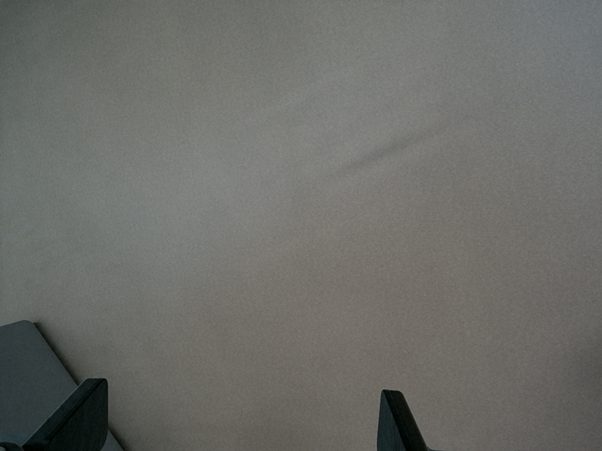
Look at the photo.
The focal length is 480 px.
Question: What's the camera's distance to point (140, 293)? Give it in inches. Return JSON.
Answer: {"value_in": 22.6}

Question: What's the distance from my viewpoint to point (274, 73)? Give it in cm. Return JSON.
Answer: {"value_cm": 49.0}

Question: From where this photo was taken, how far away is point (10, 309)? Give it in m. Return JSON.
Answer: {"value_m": 0.669}

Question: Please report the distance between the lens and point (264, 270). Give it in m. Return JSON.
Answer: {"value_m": 0.506}

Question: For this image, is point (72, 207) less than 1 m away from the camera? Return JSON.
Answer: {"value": true}

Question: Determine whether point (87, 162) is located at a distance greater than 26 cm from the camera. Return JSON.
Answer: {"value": true}

